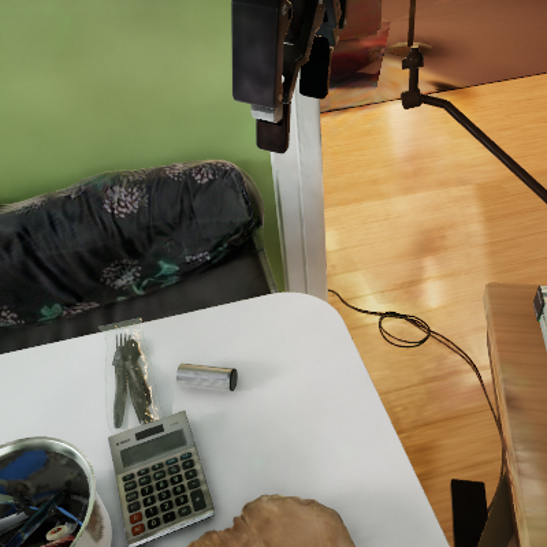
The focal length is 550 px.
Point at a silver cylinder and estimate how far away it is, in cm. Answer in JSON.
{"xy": [224, 382], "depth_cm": 76.7}
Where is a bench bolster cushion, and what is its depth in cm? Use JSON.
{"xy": [108, 222], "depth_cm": 121.6}
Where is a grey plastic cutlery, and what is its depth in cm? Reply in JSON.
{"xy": [131, 379], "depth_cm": 79.4}
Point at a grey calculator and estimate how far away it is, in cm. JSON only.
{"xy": [171, 476], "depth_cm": 67.7}
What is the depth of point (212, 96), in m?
1.282
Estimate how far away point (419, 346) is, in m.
1.784
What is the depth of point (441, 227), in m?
2.254
